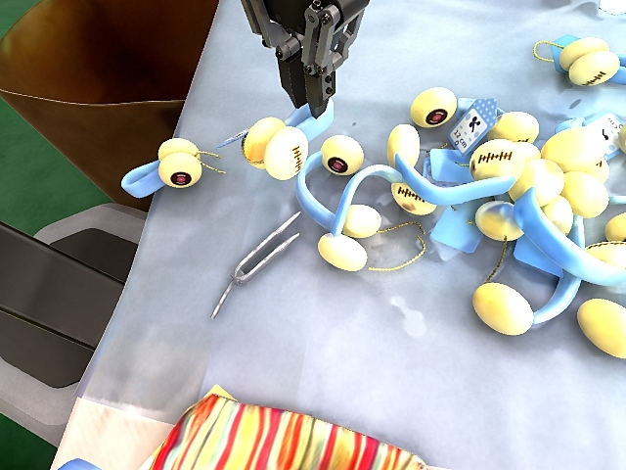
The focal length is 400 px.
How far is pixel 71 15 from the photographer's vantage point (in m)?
0.99

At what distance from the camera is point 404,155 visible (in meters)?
0.36

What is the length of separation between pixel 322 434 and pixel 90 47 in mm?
1173

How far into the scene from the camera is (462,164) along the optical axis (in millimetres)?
388

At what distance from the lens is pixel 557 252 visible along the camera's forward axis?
30.9 cm

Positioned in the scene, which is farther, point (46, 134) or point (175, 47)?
point (175, 47)

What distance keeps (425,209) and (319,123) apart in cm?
12.1

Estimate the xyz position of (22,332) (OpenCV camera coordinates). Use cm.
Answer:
(-58.8, 19.7, 80.6)

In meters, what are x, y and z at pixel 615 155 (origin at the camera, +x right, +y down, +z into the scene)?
(0.291, -0.077, 0.382)

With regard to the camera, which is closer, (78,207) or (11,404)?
(11,404)

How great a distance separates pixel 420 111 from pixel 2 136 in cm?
172.9

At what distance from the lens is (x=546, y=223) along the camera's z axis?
308mm

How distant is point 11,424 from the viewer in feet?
3.38

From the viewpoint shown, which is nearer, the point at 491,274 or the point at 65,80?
the point at 491,274

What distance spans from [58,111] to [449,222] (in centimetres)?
79.1

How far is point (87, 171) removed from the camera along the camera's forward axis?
1031 mm

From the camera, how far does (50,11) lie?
955mm

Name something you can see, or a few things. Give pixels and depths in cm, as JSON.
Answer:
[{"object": "yellow blue accessory", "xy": [275, 150], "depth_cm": 29.7}]
